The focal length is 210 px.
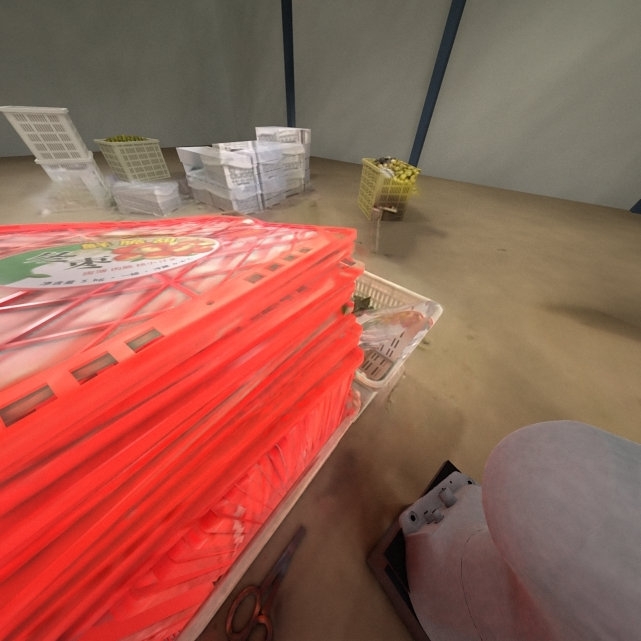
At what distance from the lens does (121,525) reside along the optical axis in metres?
0.136

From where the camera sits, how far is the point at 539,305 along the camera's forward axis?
3.569 ft

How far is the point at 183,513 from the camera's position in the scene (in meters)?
0.162

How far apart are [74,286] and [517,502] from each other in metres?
0.302

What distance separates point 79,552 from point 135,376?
10.6 centimetres

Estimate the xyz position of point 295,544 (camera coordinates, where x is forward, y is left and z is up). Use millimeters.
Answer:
(448, 53, -477)

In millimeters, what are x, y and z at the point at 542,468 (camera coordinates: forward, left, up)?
(112, -118, -79)

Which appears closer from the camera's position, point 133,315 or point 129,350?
point 129,350

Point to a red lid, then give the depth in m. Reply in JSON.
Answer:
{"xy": [62, 496], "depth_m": 0.099}

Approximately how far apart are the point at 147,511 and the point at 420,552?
1.181ft

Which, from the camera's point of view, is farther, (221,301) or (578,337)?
(578,337)

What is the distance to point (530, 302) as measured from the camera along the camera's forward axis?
110.3 cm

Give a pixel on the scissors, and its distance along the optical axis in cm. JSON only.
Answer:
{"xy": [255, 620], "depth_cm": 37.8}

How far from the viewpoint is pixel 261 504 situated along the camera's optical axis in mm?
285

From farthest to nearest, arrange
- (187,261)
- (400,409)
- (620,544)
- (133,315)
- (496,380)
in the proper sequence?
(496,380) → (400,409) → (187,261) → (133,315) → (620,544)

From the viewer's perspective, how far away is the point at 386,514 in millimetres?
491

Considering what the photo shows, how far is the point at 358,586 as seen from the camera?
0.415 meters

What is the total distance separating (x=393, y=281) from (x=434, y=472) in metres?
0.899

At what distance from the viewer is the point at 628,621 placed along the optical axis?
81 mm
